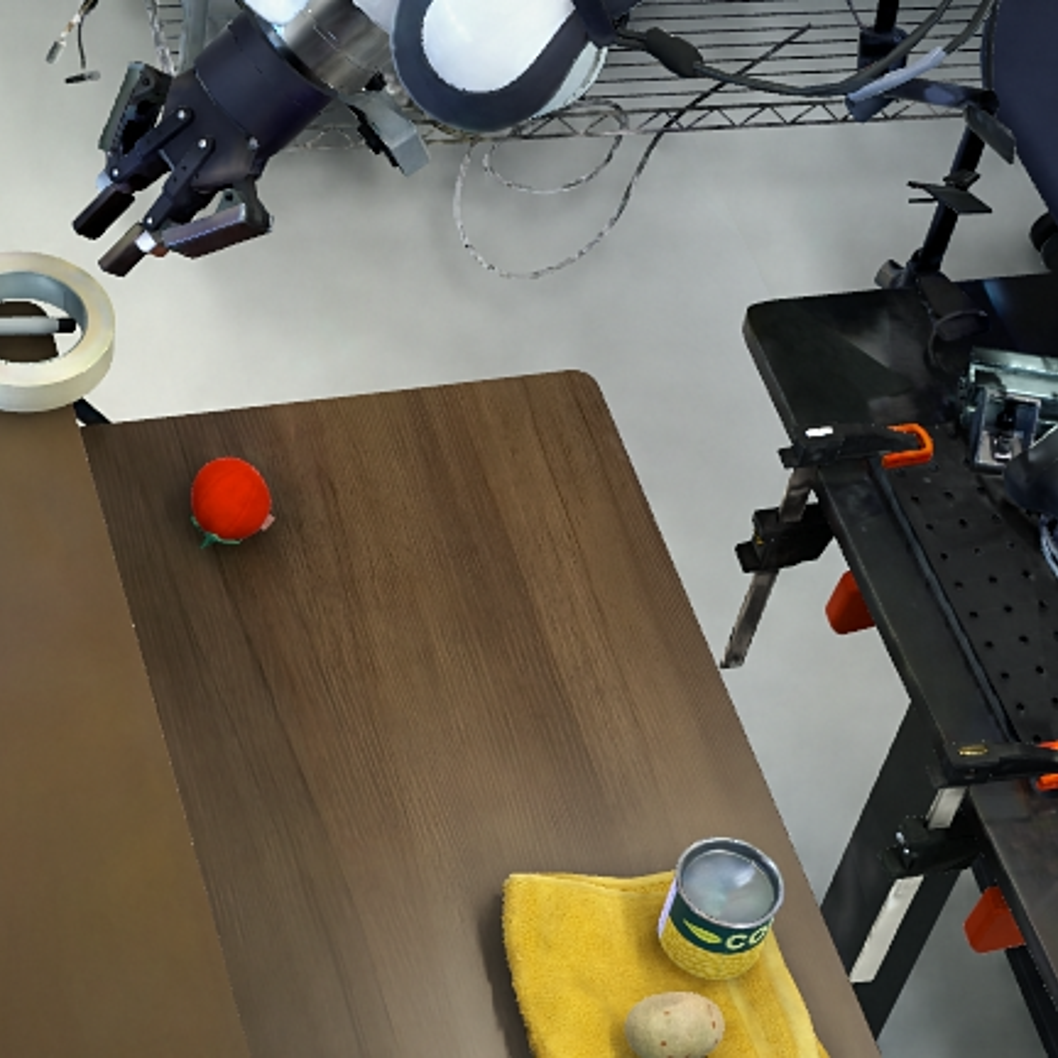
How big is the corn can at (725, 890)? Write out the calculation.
Actual span ≈ 8.4 cm
Endpoints: (689, 971), (748, 842)
Apparent span = √((748 - 689)² + (971 - 842)²) = 142 px
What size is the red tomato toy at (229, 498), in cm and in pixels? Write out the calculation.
Actual span ≈ 5.6 cm
Endpoints: (223, 458), (236, 543)
Apparent span = √((236 - 223)² + (543 - 458)²) = 86 px
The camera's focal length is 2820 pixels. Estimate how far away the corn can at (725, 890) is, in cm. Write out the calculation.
Depth = focal length × actual span / apparent span = 2820 × 8.4 / 142 = 166.8 cm
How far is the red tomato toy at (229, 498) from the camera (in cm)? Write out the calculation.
Depth = focal length × actual span / apparent span = 2820 × 5.6 / 86 = 183.6 cm
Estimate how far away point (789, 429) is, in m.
1.935
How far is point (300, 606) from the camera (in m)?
1.827
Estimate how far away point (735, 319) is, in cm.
309.8
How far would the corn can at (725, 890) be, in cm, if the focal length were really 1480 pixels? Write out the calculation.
Depth = focal length × actual span / apparent span = 1480 × 8.4 / 142 = 87.5 cm
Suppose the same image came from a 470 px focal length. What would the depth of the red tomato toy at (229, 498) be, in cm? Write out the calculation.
Depth = focal length × actual span / apparent span = 470 × 5.6 / 86 = 30.6 cm
